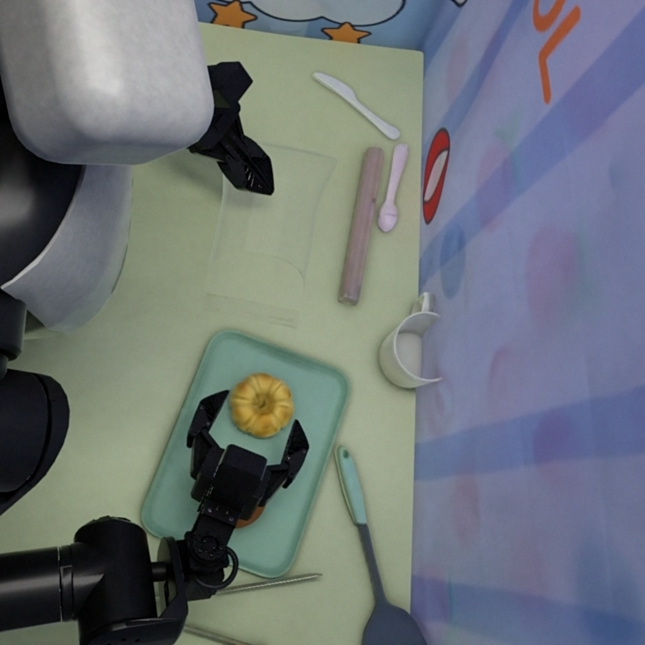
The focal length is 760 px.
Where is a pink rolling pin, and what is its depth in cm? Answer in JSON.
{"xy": [374, 163], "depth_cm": 118.3}
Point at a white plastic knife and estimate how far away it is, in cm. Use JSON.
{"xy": [336, 86], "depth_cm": 123.2}
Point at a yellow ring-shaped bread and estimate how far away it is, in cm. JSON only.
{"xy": [256, 411], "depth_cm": 105.1}
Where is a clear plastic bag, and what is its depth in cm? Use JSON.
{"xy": [250, 273], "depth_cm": 114.3}
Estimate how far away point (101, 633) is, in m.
0.71
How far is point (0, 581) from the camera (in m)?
0.72
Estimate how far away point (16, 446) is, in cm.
50.6
